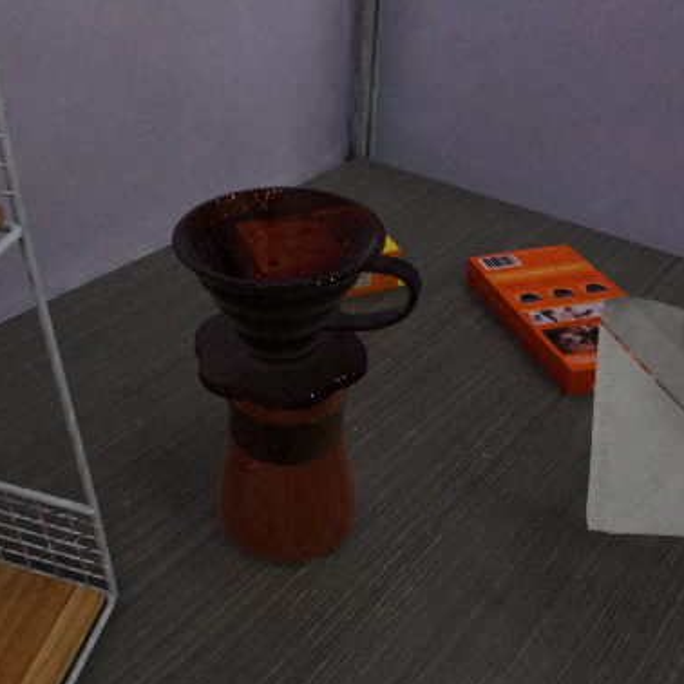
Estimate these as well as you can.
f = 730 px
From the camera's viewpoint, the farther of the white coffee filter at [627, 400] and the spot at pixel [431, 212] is the spot at pixel [431, 212].
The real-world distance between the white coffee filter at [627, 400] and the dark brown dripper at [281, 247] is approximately 0.191 m.
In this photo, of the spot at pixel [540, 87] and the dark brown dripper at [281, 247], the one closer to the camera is the dark brown dripper at [281, 247].
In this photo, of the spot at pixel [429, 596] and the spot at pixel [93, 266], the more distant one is the spot at pixel [93, 266].
